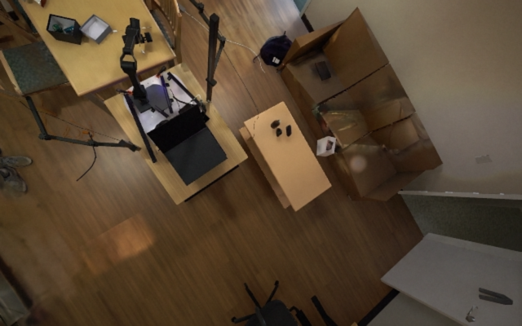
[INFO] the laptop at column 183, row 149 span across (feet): 1.2
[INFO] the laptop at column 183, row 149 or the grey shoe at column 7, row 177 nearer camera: laptop
